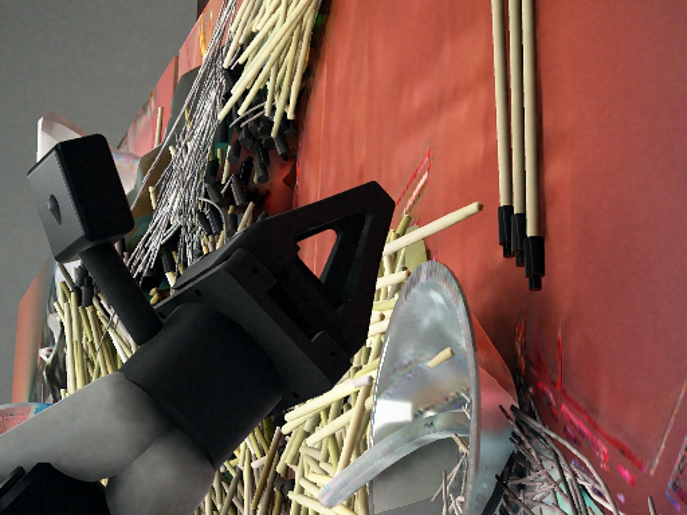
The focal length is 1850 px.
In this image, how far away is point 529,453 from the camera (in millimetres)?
807

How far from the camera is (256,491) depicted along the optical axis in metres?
1.227

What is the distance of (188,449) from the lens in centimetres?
71.9

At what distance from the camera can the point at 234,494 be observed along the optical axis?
1327mm

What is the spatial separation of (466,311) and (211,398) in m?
0.147

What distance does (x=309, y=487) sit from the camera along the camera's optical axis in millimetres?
1046

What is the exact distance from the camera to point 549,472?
2.620ft

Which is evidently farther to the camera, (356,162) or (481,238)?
(356,162)

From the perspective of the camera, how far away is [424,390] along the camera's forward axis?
0.933 m

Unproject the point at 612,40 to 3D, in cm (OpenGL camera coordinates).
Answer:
(11.3, 9.1, -77.8)

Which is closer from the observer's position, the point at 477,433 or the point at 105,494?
the point at 105,494

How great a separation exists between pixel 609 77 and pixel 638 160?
0.170 ft

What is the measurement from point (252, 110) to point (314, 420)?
13.25 inches

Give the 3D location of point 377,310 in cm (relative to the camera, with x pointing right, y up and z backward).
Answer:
(1.9, -2.9, -100.5)

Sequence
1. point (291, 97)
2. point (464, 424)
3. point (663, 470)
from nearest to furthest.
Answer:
point (663, 470)
point (464, 424)
point (291, 97)

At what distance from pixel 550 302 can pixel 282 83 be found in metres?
0.551

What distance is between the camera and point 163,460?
71.5cm
